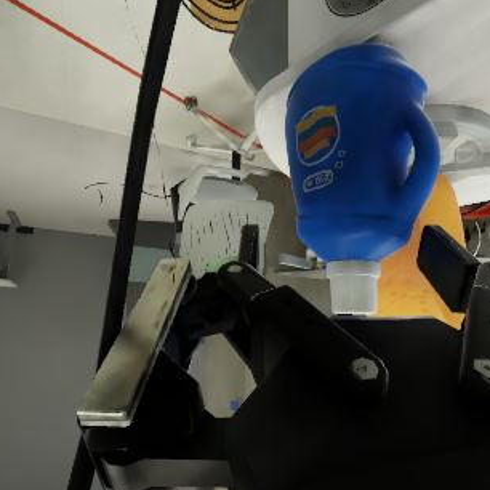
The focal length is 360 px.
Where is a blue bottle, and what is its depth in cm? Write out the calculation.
Pixel: (345, 144)
Edges: (350, 44), (377, 260)
Span in the image = √((377 − 350)² + (260 − 44)²) = 218 px
True span ≈ 9.9 cm
Depth = focal length × true span ÷ span in the image = 360 × 9.9 ÷ 218 = 16.3 cm
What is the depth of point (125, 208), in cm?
8.9
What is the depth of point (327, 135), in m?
0.166
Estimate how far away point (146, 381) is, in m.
0.077
